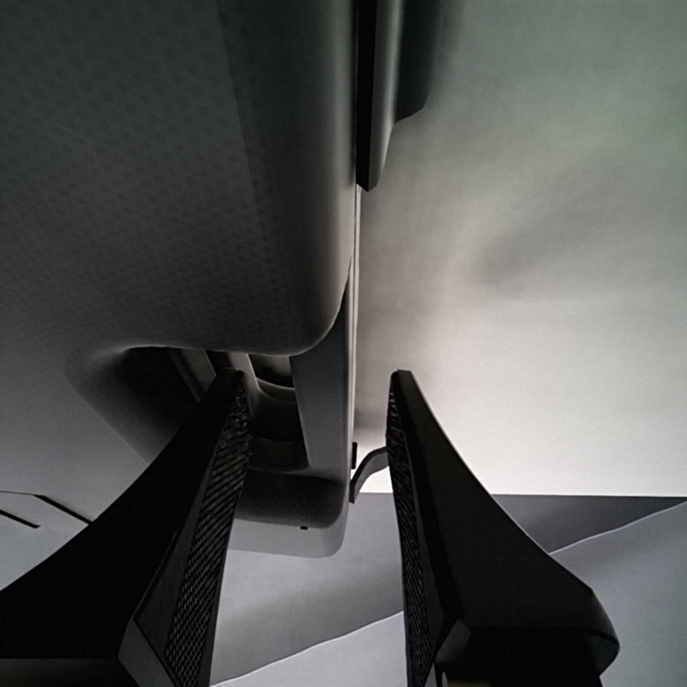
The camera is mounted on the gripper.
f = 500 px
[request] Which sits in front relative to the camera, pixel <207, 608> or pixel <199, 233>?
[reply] pixel <199, 233>
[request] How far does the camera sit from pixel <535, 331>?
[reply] 15.7 cm
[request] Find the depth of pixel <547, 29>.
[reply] 8.3 cm
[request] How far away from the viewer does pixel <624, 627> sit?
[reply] 43.6 cm
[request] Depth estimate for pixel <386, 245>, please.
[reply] 13.1 cm
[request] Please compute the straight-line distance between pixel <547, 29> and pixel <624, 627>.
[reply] 51.1 cm
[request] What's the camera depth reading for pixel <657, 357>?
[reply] 16.3 cm
